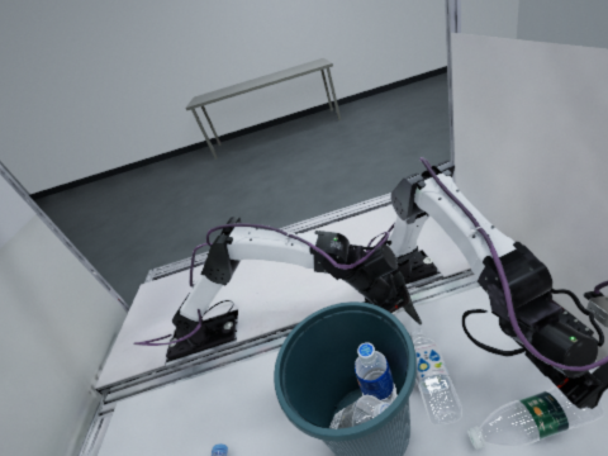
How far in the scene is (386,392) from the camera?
0.584 meters

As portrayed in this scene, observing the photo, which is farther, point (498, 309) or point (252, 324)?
point (252, 324)

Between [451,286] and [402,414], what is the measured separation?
1.551 ft

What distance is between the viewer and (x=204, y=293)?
31.73 inches

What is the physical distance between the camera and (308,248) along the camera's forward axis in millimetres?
644

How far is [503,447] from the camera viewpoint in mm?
553

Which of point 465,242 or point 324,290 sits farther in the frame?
point 324,290

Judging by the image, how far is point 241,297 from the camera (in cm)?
109.2

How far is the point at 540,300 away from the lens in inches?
17.17

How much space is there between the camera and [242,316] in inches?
40.14

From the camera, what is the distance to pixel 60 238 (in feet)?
3.479

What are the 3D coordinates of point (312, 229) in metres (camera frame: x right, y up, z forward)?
(0.037, -0.008, 1.323)

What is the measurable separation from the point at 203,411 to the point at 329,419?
0.321 m

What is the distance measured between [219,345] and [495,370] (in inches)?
28.16

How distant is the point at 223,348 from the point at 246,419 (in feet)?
0.789

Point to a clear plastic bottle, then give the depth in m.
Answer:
(430, 374), 0.633 m

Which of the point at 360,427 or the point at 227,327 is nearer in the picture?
the point at 360,427

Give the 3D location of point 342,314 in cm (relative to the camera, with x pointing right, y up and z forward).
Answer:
(7.4, -16.4, 61.2)
